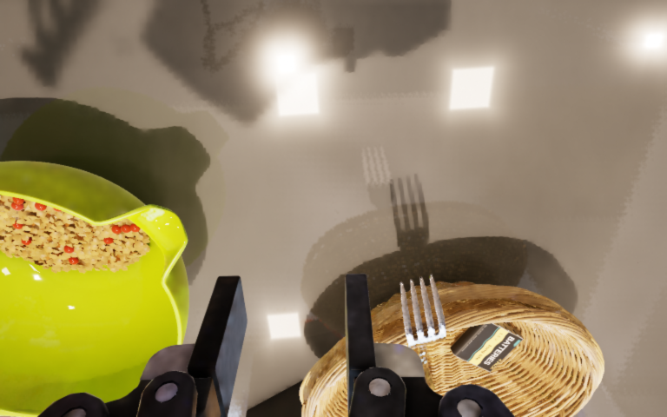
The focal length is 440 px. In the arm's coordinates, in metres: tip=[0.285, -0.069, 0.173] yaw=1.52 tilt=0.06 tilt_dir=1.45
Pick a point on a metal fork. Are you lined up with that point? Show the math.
Metal fork: at (420, 345)
Going straight down, the gripper lands at: (301, 113)
Gap right in the image ≈ 0.071 m
Gap up in the image ≈ -0.121 m
Image right, in the arm's axes = (cos(yaw), sin(yaw)) = (cos(1.52), sin(1.52)) = (0.051, 0.999)
Image up, in the arm's axes = (-sin(yaw), cos(yaw)) = (-0.999, 0.051)
Move = gap right * image right + gap up * image up = 0.071 * (0.051, 0.999) + (-0.121) * (-0.999, 0.051) = (0.124, 0.065) m
New position = tip + move = (0.285, -0.069) + (0.124, 0.065) = (0.409, -0.004) m
Distance to move = sqrt(0.124^2 + 0.065^2) = 0.140 m
Lined up (within 0.02 m)? 0.140 >= 0.02, so no
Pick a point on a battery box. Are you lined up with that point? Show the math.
Battery box: at (484, 340)
Going straight down, the gripper lands at: (301, 113)
Gap right in the image ≈ 0.141 m
Gap up in the image ≈ -0.180 m
Image right, in the arm's axes = (cos(yaw), sin(yaw)) = (cos(1.52), sin(1.52)) = (0.051, 0.999)
Image up, in the arm's axes = (-sin(yaw), cos(yaw)) = (-0.999, 0.051)
Move = gap right * image right + gap up * image up = 0.141 * (0.051, 0.999) + (-0.180) * (-0.999, 0.051) = (0.187, 0.132) m
New position = tip + move = (0.285, -0.069) + (0.187, 0.132) = (0.472, 0.063) m
Distance to move = sqrt(0.187^2 + 0.132^2) = 0.229 m
Lined up (within 0.02 m)? 0.229 >= 0.02, so no
